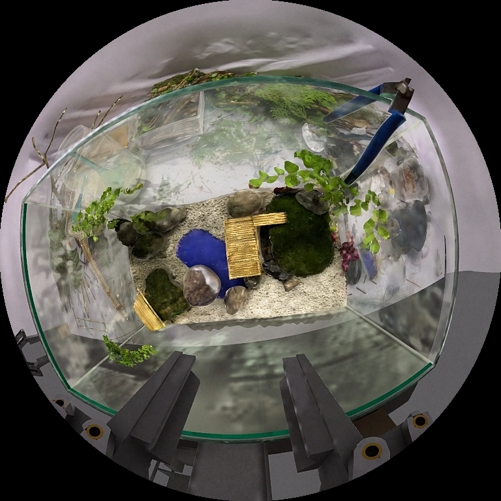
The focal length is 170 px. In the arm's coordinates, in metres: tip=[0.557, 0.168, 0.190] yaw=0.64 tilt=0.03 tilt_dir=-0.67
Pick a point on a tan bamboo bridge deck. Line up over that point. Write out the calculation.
Tan bamboo bridge deck: at (242, 244)
Spot straight below the gripper: (246, 280)
Offset right in the image ≈ -0.006 m
Offset up in the image ≈ 0.066 m
Image right, in the arm's axes = (cos(yaw), sin(yaw)) = (cos(0.64), sin(0.64)) = (0.802, 0.597)
Image up, in the arm's axes = (-sin(yaw), cos(yaw)) = (-0.597, 0.802)
Move = offset right * image right + offset up * image up = -0.006 * (0.802, 0.597) + 0.066 * (-0.597, 0.802) = (-0.044, 0.049) m
New position = tip + move = (0.557, 0.168) + (-0.044, 0.049) = (0.513, 0.217) m
Length of the move = sqrt((-0.044)^2 + 0.049^2) = 0.066 m
Already lined up (within 0.02 m)? 0.066 >= 0.02, so no
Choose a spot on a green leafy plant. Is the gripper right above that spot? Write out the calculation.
Green leafy plant: at (319, 165)
Spot straight below the gripper: (246, 280)
Offset right in the image ≈ 0.082 m
Offset up in the image ≈ 0.153 m
Image right, in the arm's axes = (cos(yaw), sin(yaw)) = (cos(0.64), sin(0.64)) = (0.802, 0.597)
Image up, in the arm's axes = (-sin(yaw), cos(yaw)) = (-0.597, 0.802)
Move = offset right * image right + offset up * image up = 0.082 * (0.802, 0.597) + 0.153 * (-0.597, 0.802) = (-0.026, 0.172) m
New position = tip + move = (0.557, 0.168) + (-0.026, 0.172) = (0.531, 0.340) m
Length of the move = sqrt((-0.026)^2 + 0.172^2) = 0.174 m
Lined up (within 0.02 m)? 0.174 >= 0.02, so no
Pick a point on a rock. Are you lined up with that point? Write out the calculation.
Rock: at (201, 282)
Spot straight below the gripper: (246, 280)
Offset right in the image ≈ -0.075 m
Offset up in the image ≈ 0.003 m
Image right, in the arm's axes = (cos(yaw), sin(yaw)) = (cos(0.64), sin(0.64)) = (0.802, 0.597)
Image up, in the arm's axes = (-sin(yaw), cos(yaw)) = (-0.597, 0.802)
Move = offset right * image right + offset up * image up = -0.075 * (0.802, 0.597) + 0.003 * (-0.597, 0.802) = (-0.062, -0.042) m
New position = tip + move = (0.557, 0.168) + (-0.062, -0.042) = (0.495, 0.126) m
Length of the move = sqrt((-0.062)^2 + (-0.042)^2) = 0.075 m
Lined up (within 0.02 m)? 0.075 >= 0.02, so no
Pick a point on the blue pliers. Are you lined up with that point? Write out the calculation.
Blue pliers: at (367, 154)
Spot straight below the gripper: (246, 280)
Offset right in the image ≈ 0.112 m
Offset up in the image ≈ 0.150 m
Image right, in the arm's axes = (cos(yaw), sin(yaw)) = (cos(0.64), sin(0.64)) = (0.802, 0.597)
Image up, in the arm's axes = (-sin(yaw), cos(yaw)) = (-0.597, 0.802)
Move = offset right * image right + offset up * image up = 0.112 * (0.802, 0.597) + 0.150 * (-0.597, 0.802) = (0.000, 0.187) m
New position = tip + move = (0.557, 0.168) + (0.000, 0.187) = (0.557, 0.355) m
Length of the move = sqrt(0.000^2 + 0.187^2) = 0.187 m
Lined up (within 0.02 m)? 0.187 >= 0.02, so no
